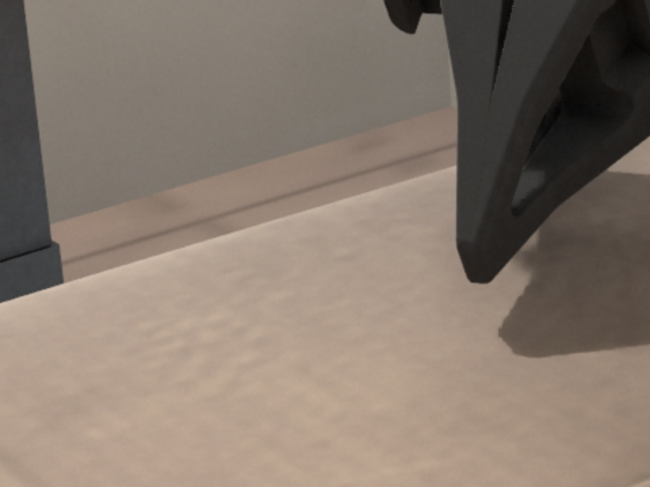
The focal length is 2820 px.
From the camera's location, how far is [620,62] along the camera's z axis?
24.93 inches

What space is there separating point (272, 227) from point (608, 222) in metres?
0.078

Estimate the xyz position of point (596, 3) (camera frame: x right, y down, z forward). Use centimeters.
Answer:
(5.8, -5.1, 60.2)

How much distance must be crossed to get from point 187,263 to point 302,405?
80mm

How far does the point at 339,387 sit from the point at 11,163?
2.447ft

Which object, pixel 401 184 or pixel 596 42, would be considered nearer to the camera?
pixel 596 42

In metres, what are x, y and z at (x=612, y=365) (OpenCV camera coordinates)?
(0.059, 0.025, 0.584)

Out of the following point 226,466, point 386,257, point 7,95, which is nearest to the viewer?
point 226,466

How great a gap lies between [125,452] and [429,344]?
75 mm

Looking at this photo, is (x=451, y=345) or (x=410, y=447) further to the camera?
(x=451, y=345)

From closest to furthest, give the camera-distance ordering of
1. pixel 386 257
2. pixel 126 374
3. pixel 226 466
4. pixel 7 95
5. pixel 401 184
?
1. pixel 226 466
2. pixel 126 374
3. pixel 386 257
4. pixel 401 184
5. pixel 7 95

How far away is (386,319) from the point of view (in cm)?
61.1

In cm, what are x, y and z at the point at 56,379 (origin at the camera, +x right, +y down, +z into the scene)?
(-5.6, 2.9, 59.3)

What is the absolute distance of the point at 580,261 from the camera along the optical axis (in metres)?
0.634

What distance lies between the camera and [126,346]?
0.605 meters

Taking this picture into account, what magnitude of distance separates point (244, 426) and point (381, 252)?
0.295ft

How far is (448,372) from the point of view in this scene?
1.919ft

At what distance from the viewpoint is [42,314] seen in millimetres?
623

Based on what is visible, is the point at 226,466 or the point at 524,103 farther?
the point at 524,103

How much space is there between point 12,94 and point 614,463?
78.9 centimetres

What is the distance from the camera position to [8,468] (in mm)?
557

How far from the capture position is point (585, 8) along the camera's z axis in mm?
600

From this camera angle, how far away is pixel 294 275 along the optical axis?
2.085 ft
